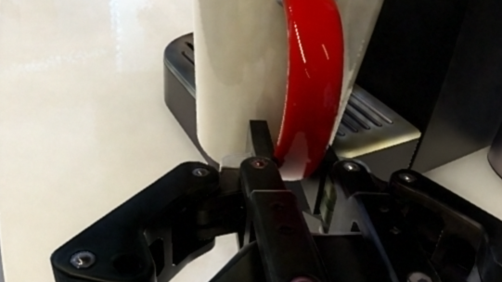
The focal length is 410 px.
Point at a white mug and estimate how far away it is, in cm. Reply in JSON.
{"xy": [318, 22], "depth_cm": 11.7}
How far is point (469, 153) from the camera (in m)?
0.299
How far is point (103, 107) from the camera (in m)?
0.318
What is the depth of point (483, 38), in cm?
21.6
